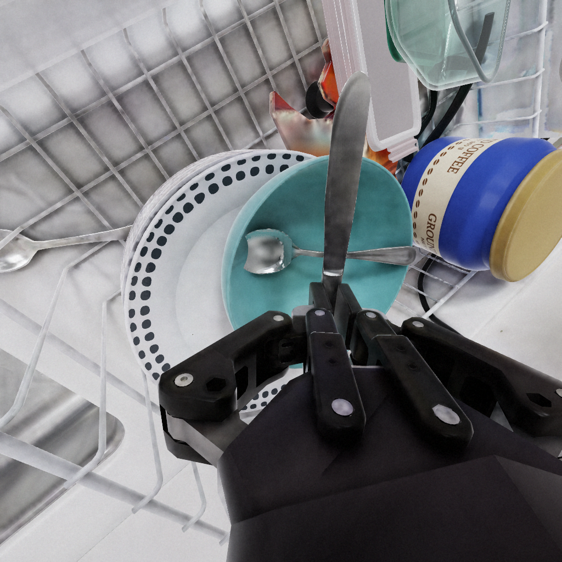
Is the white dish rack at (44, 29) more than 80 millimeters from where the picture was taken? Yep.
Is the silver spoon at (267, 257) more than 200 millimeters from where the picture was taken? Yep.
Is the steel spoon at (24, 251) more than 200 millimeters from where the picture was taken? Yep.
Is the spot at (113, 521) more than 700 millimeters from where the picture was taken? Nope.
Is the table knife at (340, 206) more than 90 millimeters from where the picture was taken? Yep.
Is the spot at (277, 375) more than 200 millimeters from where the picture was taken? Nope.
